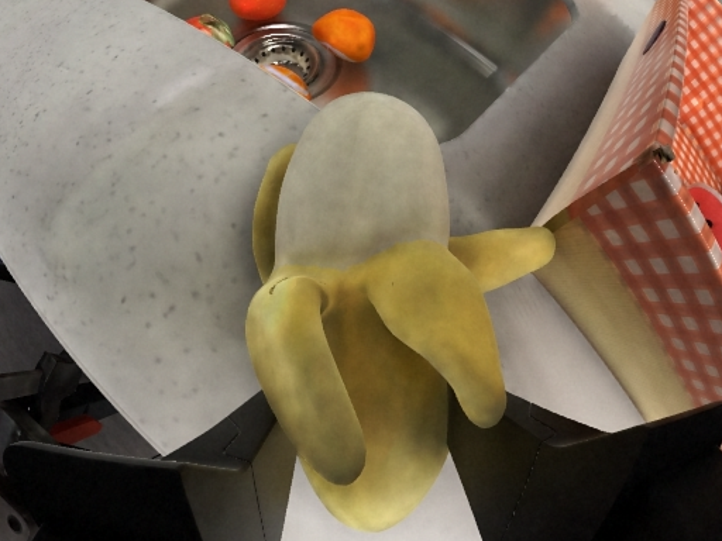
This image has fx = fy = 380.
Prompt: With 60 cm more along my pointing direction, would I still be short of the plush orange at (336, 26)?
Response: no

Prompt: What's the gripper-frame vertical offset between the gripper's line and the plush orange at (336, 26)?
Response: Approximately 20.5 cm up.

